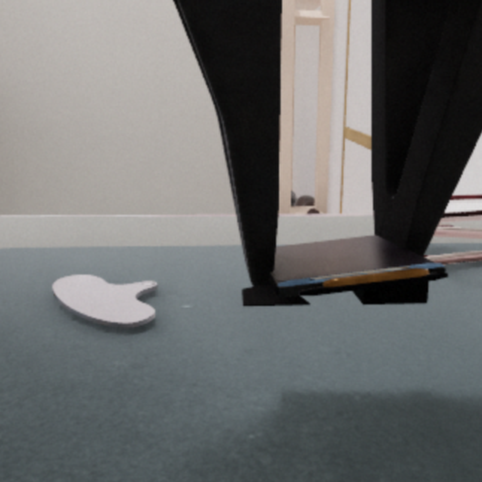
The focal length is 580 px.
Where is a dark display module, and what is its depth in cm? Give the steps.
Position in the image: (399, 270)
Endpoints: (273, 270), (446, 268)
Size in the image = √((446 - 273)² + (270 - 268)²) = 173 px
Real size ≈ 2.9 cm
Distance from the camera = focal length × real size / size in the image = 580 × 2.9 / 173 = 9.7 cm
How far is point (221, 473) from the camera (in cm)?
9.1
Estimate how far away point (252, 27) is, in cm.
7.5
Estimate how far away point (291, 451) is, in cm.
9.6
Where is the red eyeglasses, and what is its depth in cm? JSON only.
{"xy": [458, 212], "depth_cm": 18.1}
